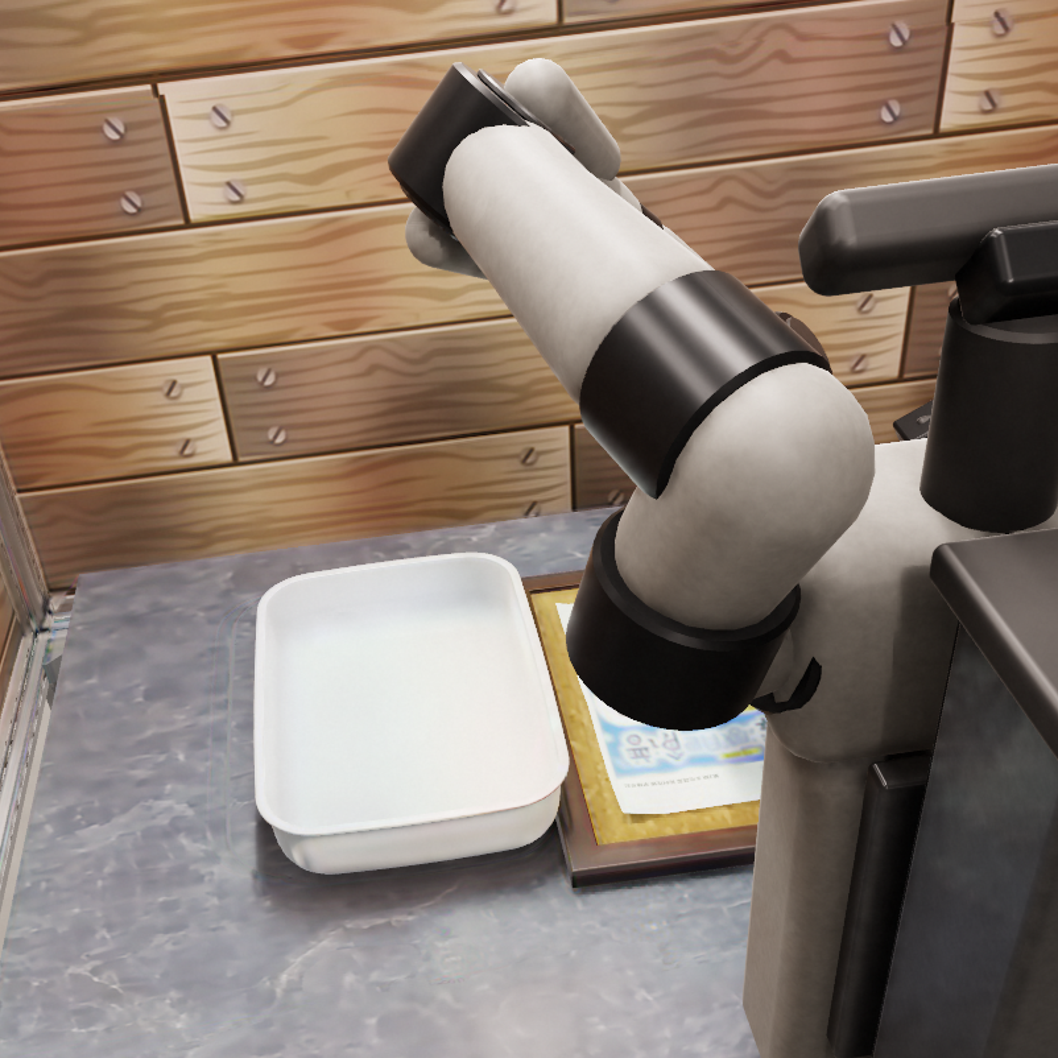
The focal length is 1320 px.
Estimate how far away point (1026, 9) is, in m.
1.18
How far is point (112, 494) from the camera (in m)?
1.38
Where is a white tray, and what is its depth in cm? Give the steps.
Position in the image: (347, 776)
Edge pixels: (254, 733), (553, 691)
Apparent size = √((553 - 254)² + (733 - 691)²) = 302 px
True size ≈ 25.2 cm
Depth = focal length · true size / apparent size = 1320 · 25.2 / 302 = 110.1 cm
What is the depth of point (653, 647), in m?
0.57
